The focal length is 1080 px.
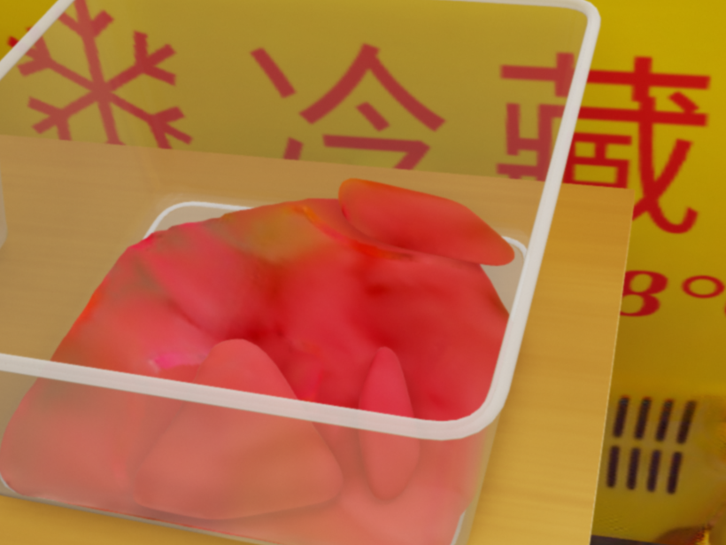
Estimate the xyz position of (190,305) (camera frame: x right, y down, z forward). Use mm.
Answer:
(-95, 18, 599)

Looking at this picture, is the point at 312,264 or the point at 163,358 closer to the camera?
the point at 163,358

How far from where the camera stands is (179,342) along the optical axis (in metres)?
0.579

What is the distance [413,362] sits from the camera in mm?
551

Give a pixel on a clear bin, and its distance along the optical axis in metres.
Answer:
(90,167), 0.627 metres

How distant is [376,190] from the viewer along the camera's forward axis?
62.8 centimetres

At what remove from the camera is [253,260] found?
0.620 m

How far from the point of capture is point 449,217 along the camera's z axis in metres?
0.616

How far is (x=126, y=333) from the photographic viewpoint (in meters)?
0.587

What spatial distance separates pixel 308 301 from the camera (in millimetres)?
592

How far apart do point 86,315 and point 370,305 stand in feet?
0.520

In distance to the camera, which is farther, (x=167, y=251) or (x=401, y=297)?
(x=167, y=251)

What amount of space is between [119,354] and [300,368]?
0.099 m

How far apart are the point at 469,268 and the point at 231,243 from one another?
0.463 feet

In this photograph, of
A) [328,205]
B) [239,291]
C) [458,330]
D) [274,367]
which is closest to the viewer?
[274,367]

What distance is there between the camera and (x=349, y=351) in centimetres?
56.1

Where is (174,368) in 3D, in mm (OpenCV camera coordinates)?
(-98, 50, 565)

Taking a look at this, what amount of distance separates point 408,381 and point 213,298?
0.419 ft
